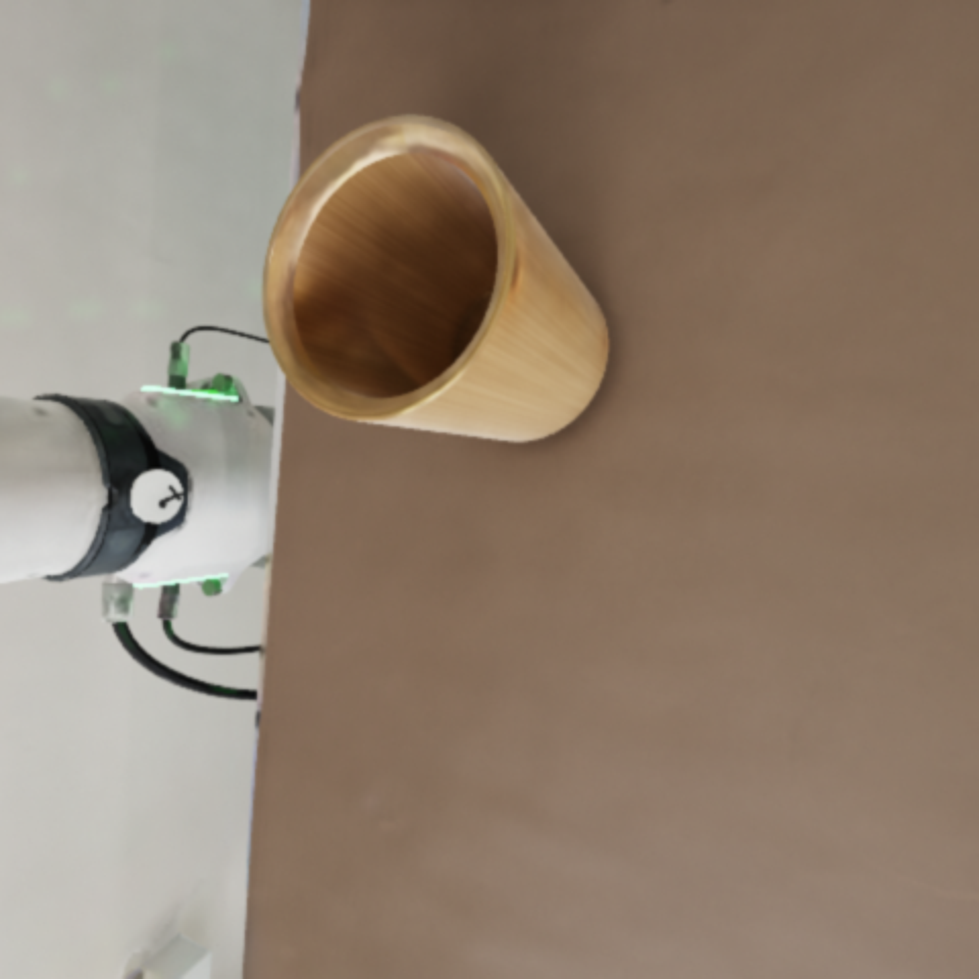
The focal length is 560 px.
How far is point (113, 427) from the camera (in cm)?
34.8
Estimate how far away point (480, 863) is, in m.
0.292
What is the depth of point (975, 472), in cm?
20.9
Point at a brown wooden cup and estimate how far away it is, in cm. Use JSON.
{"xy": [464, 313], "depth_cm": 26.5}
